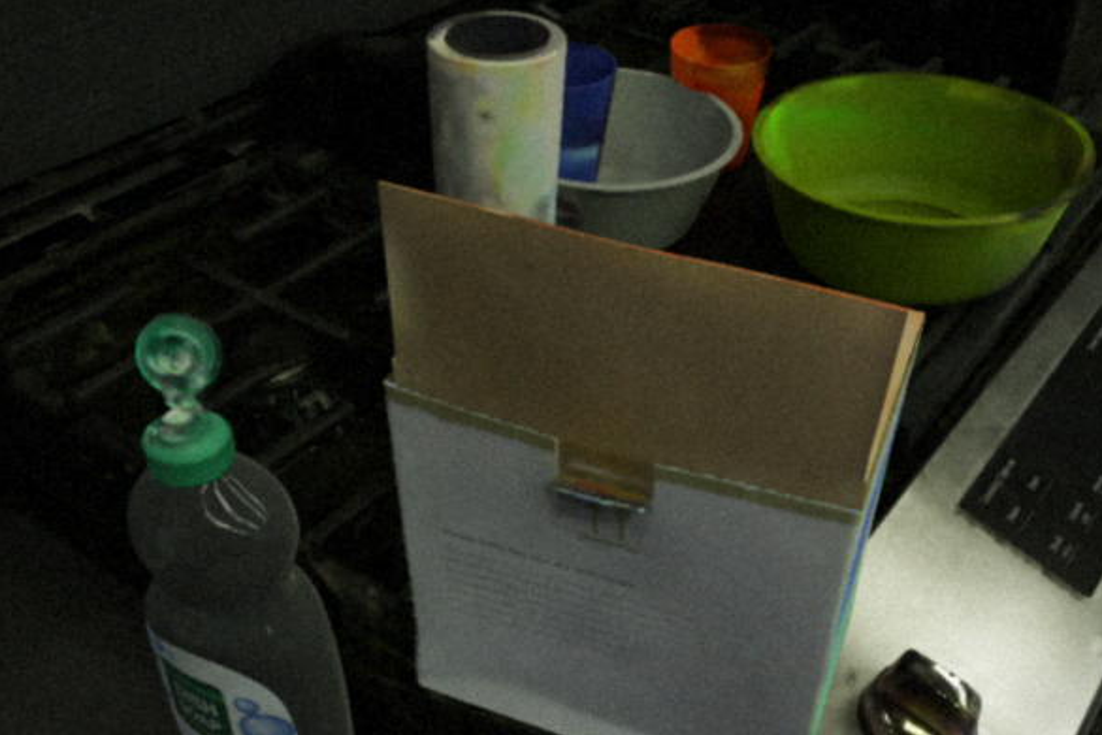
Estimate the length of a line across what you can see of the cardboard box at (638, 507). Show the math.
True span ≈ 15.8 cm
Opposite edges: (391, 446), (862, 563)
Span in the image = √((862 - 391)² + (563 - 446)²) = 485 px
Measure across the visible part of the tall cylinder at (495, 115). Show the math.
True span ≈ 5.2 cm
Opposite edges: (429, 111), (560, 120)
Span in the image = √((560 - 429)² + (120 - 111)²) = 131 px
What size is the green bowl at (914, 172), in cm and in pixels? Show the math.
True span ≈ 17.6 cm
Opposite edges: (768, 188), (1084, 188)
Span in the image = 1084 - 768 = 316 px
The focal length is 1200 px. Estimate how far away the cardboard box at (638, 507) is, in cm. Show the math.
Distance = focal length · true span / span in the image = 1200 · 15.8 / 485 = 39.1 cm
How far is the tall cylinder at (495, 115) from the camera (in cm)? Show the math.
Distance = focal length · true span / span in the image = 1200 · 5.2 / 131 = 47.6 cm
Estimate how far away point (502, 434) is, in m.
0.374
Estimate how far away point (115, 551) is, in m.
0.645
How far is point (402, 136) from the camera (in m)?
0.837
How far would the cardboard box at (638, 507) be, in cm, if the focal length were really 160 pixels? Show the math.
Distance = focal length · true span / span in the image = 160 · 15.8 / 485 = 5.2 cm
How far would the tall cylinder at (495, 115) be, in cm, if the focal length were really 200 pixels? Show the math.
Distance = focal length · true span / span in the image = 200 · 5.2 / 131 = 7.9 cm
